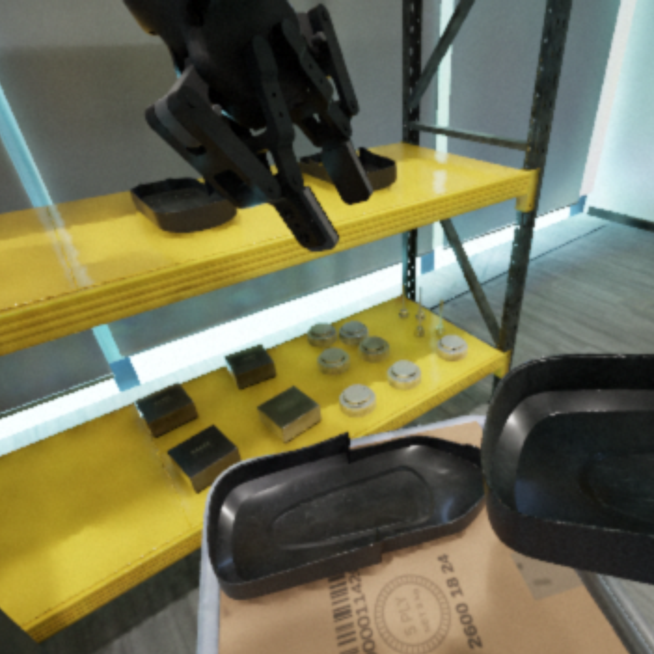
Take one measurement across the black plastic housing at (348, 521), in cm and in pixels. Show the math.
Real size ≈ 14.8 cm
Opposite edges: (326, 439), (362, 568)
Size in the image = √((362 - 326)² + (568 - 439)²) = 134 px
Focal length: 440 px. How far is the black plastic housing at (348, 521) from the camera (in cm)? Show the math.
Distance = focal length × real size / size in the image = 440 × 14.8 / 134 = 48.6 cm
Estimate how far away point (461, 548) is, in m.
0.455
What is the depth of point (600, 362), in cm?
28.9
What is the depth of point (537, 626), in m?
0.395
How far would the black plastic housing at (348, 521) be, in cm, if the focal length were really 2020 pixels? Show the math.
Distance = focal length × real size / size in the image = 2020 × 14.8 / 134 = 223.1 cm
